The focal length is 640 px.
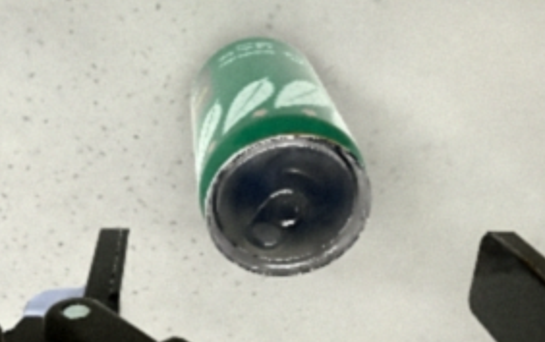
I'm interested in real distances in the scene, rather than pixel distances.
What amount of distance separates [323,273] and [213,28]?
0.487 ft

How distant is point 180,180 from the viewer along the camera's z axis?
0.320 m

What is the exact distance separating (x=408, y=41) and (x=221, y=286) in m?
0.156

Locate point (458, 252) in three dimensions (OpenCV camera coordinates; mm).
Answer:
(97, 44, 364)

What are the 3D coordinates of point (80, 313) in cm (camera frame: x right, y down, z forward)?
(-3.4, 2.5, 10.8)

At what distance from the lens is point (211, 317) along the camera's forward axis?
0.364 meters

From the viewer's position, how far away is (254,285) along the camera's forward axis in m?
0.356

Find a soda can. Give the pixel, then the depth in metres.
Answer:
(285, 196), 0.213 metres

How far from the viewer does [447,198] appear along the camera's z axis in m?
0.347

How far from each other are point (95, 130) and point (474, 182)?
18.9cm

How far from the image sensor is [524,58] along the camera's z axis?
1.040 feet

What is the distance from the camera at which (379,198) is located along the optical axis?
0.341 meters

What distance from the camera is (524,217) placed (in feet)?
1.177

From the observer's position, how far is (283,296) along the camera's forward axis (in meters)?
0.363

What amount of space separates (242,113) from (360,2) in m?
0.101
